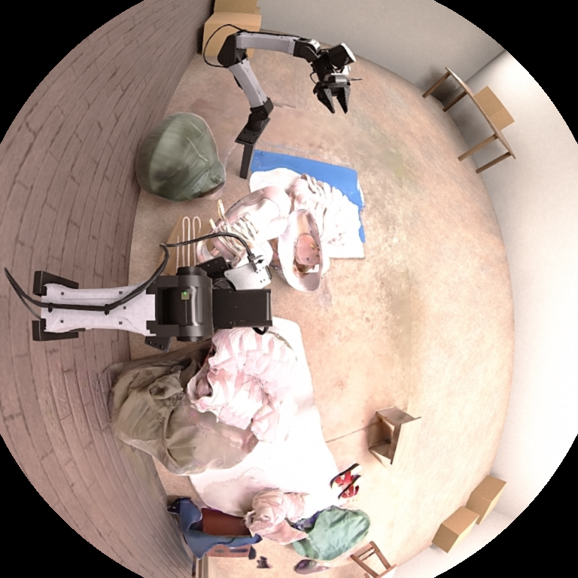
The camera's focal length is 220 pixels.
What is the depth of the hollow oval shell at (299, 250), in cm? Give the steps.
True size ≈ 26.1 cm
Opposite edges: (292, 211), (308, 291)
Apparent size = √((308 - 292)² + (291 - 211)²) = 82 px
Distance = focal length × true size / apparent size = 220 × 26.1 / 82 = 70.0 cm
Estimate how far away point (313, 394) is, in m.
1.02
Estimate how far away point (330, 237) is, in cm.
107.6
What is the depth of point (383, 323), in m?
1.23
